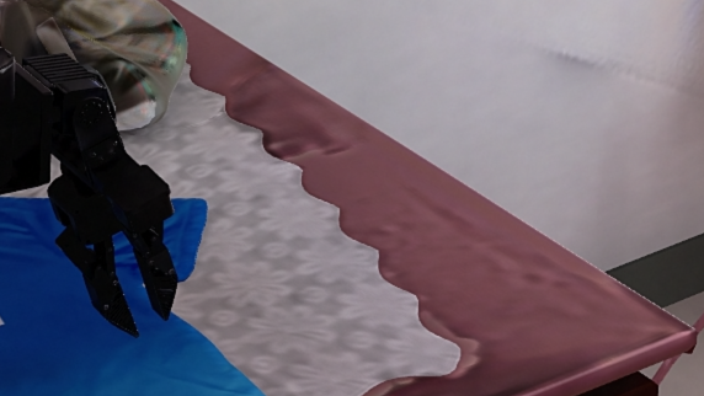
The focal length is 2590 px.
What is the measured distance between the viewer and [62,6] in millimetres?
2938

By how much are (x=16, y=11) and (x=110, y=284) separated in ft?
2.17

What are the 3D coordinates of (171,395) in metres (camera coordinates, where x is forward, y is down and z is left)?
(2.384, 0.182, 0.166)

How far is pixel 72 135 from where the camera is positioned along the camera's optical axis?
2239 millimetres

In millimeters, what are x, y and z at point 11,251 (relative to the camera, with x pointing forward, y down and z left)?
(2628, 54, 346)

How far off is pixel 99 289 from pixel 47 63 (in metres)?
0.22

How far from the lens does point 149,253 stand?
7.761 feet

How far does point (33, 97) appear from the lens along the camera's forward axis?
2229 mm

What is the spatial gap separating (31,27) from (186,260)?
43.9 cm

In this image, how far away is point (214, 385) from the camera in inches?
94.39

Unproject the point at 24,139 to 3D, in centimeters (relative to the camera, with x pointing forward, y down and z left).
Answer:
(226.1, -5.1, 28.7)

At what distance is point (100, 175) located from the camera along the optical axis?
2.24 meters

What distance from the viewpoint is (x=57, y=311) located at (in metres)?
2.52

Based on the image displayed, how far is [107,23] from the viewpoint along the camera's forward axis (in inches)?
115.42

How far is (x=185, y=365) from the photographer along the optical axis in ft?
7.97
